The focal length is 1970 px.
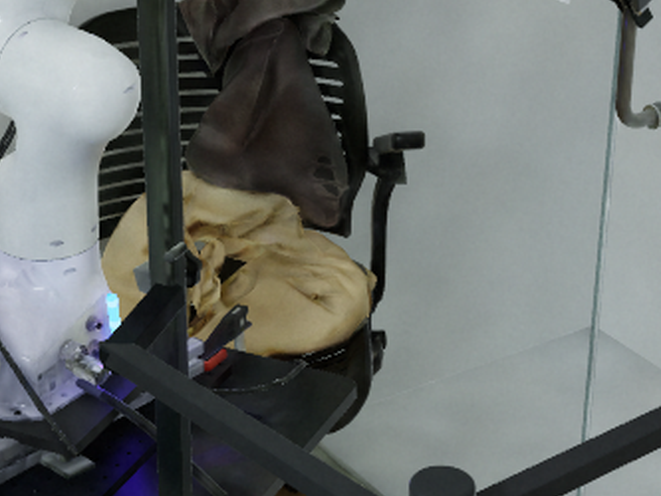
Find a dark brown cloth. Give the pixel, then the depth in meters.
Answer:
[286,116], 2.853 meters

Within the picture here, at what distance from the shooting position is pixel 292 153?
2.888 meters

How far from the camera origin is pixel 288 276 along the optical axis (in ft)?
9.309

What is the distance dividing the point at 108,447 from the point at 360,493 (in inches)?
25.81

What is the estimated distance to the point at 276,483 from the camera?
2.066 metres

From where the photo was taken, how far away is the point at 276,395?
2208mm

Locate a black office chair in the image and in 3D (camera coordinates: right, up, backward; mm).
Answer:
[392,173], at (90, 109, -2878)

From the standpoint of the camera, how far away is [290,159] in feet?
9.485

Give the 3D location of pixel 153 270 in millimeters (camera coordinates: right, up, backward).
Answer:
(-159, -21, -1775)

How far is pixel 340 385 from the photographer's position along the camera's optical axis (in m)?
2.228

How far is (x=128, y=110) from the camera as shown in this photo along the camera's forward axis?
1.945m

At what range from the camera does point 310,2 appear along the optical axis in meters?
2.810

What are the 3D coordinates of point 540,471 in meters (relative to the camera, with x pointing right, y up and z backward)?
(0.157, -0.166, -1.466)
